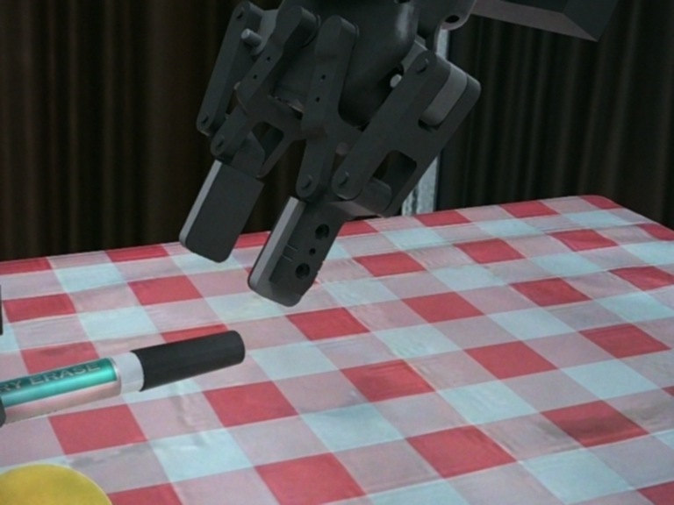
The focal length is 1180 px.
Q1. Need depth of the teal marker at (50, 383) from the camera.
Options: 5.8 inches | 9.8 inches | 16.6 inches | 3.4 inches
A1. 16.6 inches

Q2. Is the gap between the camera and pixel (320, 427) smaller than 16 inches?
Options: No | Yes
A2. No

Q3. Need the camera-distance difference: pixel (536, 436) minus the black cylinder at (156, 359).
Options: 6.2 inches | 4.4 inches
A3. 6.2 inches

